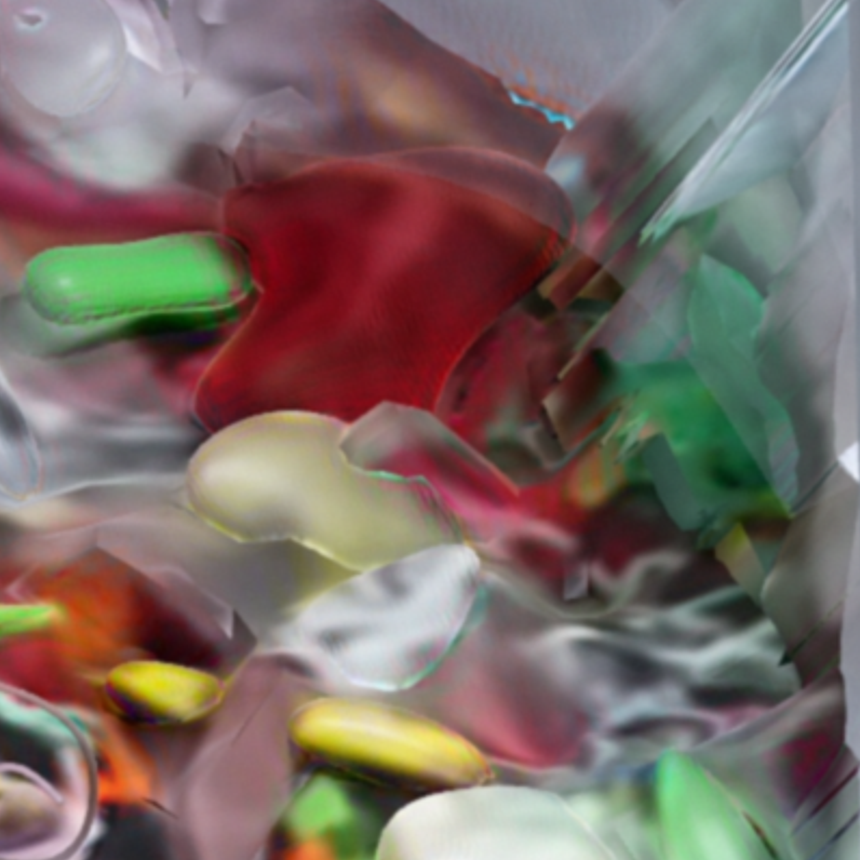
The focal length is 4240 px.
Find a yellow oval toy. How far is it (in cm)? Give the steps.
Location: (180, 694)
Edges: (105, 692), (222, 692)
Apparent span = 222 - 105 = 117 px
Actual span ≈ 2.1 cm
Distance = focal length · actual span / apparent span = 4240 · 2.1 / 117 = 76.1 cm
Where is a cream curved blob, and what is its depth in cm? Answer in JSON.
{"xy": [266, 459], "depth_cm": 79.5}
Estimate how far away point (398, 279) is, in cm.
88.3
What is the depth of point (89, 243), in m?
0.883
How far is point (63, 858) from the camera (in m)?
0.707
